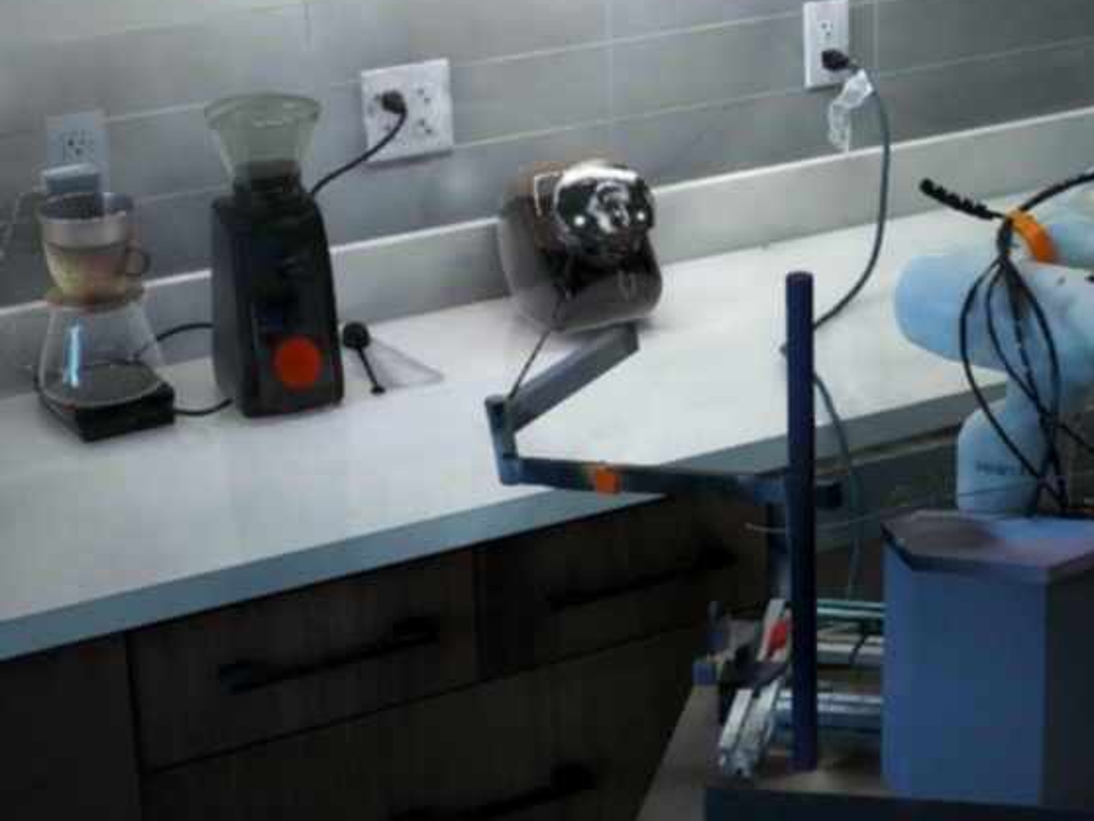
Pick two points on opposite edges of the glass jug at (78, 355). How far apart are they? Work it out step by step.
Actual span ~ 15.2 cm
Endpoints: (19, 366), (155, 341)
Apparent span = sqrt((155 - 19)**2 + (366 - 341)**2) = 138 px
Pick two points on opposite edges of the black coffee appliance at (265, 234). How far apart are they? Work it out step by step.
Actual span ~ 33.4 cm
Endpoints: (256, 125), (282, 416)
Apparent span = sqrt((282 - 256)**2 + (416 - 125)**2) = 292 px
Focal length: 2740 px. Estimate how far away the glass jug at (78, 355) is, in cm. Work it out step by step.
Distance = focal length * actual span / apparent span = 2740 * 15.2 / 138 = 301.8 cm
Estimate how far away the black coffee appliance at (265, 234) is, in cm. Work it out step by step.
Distance = focal length * actual span / apparent span = 2740 * 33.4 / 292 = 313.4 cm
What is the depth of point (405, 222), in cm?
341.0
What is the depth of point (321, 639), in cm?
282.0
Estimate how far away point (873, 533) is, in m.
3.110
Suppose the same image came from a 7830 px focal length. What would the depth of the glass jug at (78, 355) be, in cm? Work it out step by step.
Distance = focal length * actual span / apparent span = 7830 * 15.2 / 138 = 862.4 cm
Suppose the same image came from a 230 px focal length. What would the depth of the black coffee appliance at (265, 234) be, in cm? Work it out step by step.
Distance = focal length * actual span / apparent span = 230 * 33.4 / 292 = 26.3 cm
